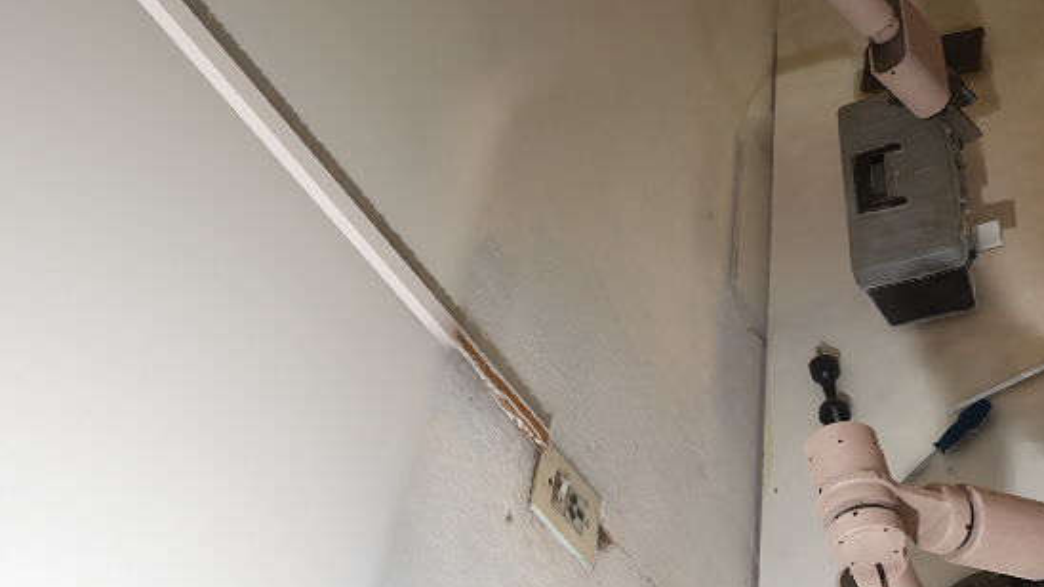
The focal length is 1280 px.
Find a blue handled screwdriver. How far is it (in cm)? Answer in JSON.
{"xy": [961, 429], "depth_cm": 151.0}
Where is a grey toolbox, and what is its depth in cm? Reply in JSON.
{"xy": [913, 229], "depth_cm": 157.3}
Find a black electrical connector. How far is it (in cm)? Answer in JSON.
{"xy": [825, 364], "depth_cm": 163.3}
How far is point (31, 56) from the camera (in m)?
0.698
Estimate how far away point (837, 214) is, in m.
1.835
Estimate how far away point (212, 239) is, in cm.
79.9
